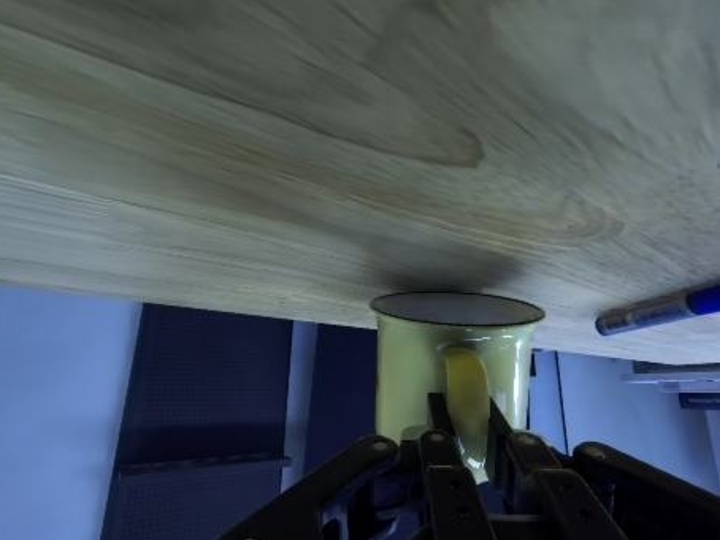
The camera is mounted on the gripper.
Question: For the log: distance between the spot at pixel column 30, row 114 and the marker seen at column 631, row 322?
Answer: 358 millimeters

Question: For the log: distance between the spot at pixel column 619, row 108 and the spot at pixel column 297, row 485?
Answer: 126 millimeters

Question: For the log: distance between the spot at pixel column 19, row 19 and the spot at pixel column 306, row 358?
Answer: 891 millimeters

